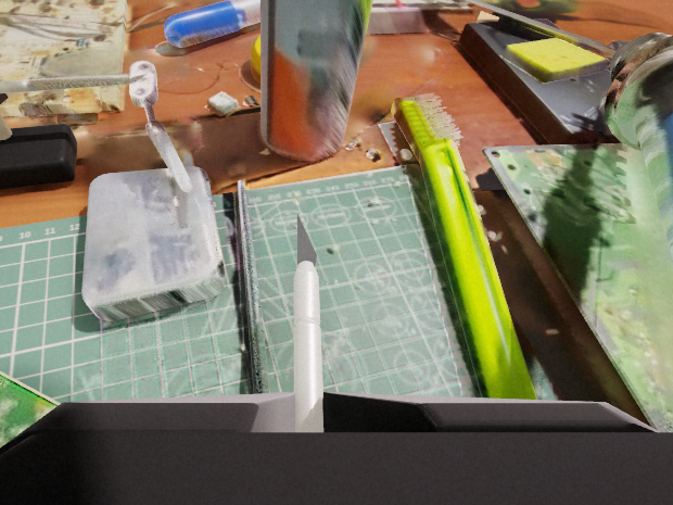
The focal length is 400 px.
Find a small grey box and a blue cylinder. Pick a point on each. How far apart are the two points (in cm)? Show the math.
Small grey box: pixel (173, 255), depth: about 15.3 cm
Blue cylinder: pixel (205, 29), depth: about 24.9 cm
Gap across the image: about 14.2 cm
Depth gap = 24.9 - 15.3 = 9.6 cm
Total distance = sqrt(gap across the image^2 + depth gap^2) = sqrt(14.2^2 + 9.6^2) = 17.1 cm
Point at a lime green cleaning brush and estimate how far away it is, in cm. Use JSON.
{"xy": [494, 348], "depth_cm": 13.9}
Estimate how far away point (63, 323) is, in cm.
14.9
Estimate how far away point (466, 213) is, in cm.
16.8
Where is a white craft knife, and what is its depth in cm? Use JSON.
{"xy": [303, 311], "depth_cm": 11.8}
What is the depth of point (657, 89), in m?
0.13
